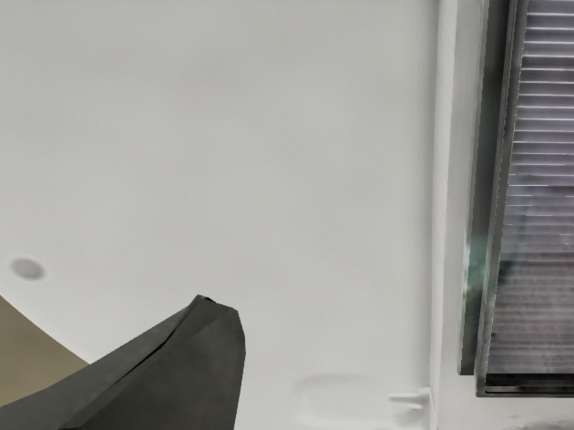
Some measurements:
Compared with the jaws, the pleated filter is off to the right.
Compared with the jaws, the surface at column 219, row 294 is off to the left.
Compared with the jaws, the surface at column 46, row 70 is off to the left.
